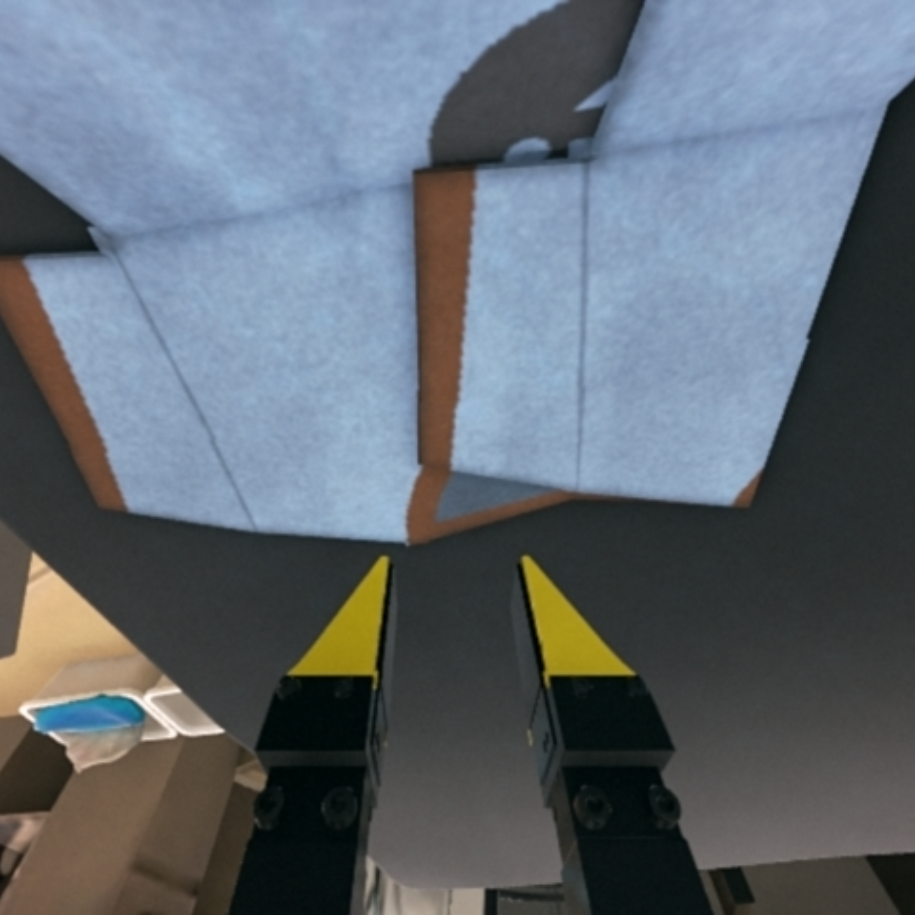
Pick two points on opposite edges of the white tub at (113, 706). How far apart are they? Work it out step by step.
Physical size ~ 35.1 cm
Edges: (82, 661), (112, 760)
Size in the image = sqrt((112 - 82)**2 + (760 - 661)**2) = 103 px
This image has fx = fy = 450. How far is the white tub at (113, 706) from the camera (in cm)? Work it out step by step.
Distance from the camera = focal length * physical size / size in the image = 450 * 35.1 / 103 = 153.3 cm
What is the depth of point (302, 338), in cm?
16.1
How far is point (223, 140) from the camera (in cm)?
11.1
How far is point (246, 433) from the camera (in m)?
0.18
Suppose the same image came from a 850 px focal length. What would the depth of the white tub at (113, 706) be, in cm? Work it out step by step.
Distance from the camera = focal length * physical size / size in the image = 850 * 35.1 / 103 = 289.7 cm
